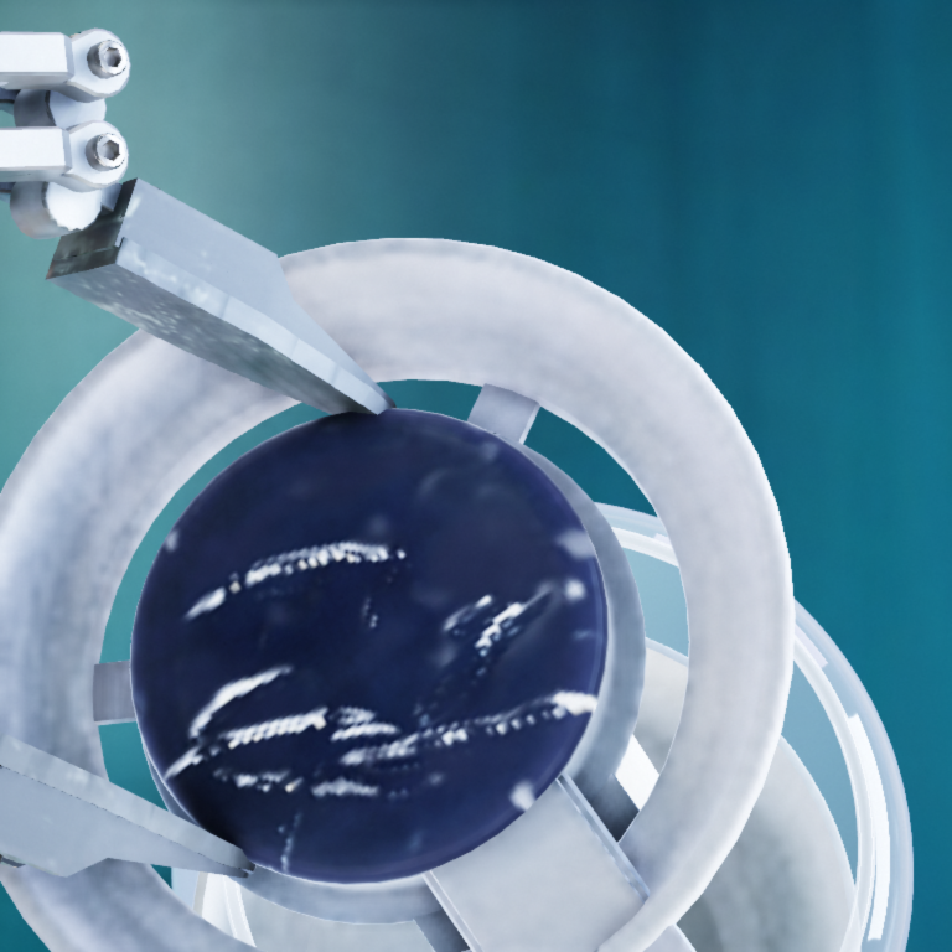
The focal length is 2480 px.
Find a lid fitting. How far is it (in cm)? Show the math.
Location: (462, 697)
Edges: (397, 238), (397, 923)
Size in pixels = 923 - 238 = 685 px
Real size ≈ 10.8 cm
Distance = focal length · real size / size in pixels = 2480 · 10.8 / 685 = 39.1 cm
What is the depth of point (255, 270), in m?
0.370
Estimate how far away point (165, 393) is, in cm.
40.7
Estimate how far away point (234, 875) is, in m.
0.370
